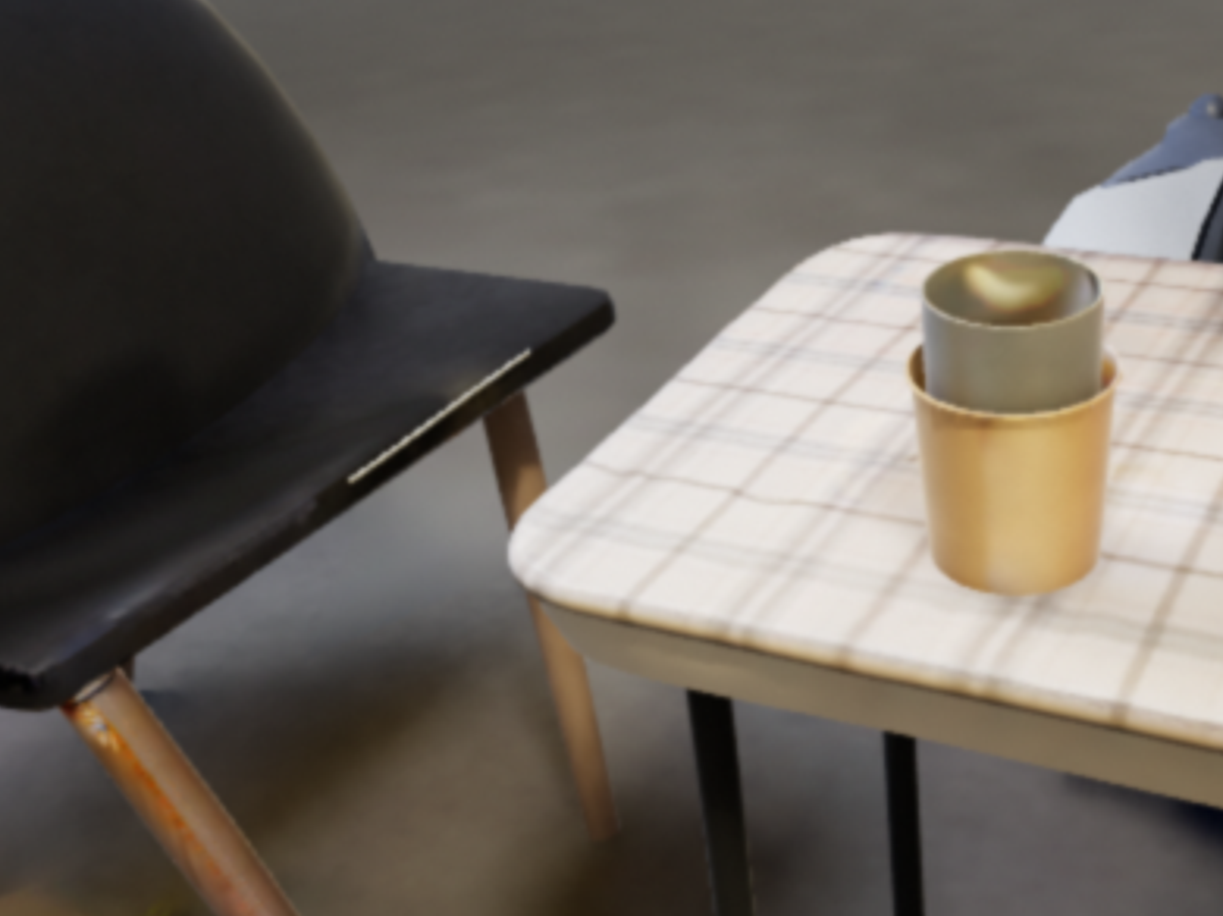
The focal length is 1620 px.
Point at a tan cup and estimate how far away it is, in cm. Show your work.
Position in the image: (1017, 506)
Opposite edges: (918, 471), (1109, 468)
Apparent size = sqrt((1109 - 918)^2 + (471 - 468)^2) = 191 px
Real size ≈ 7.7 cm
Distance from the camera = focal length * real size / apparent size = 1620 * 7.7 / 191 = 65.3 cm
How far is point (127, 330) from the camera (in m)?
0.956
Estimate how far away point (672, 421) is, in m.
0.826
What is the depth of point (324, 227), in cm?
115.9
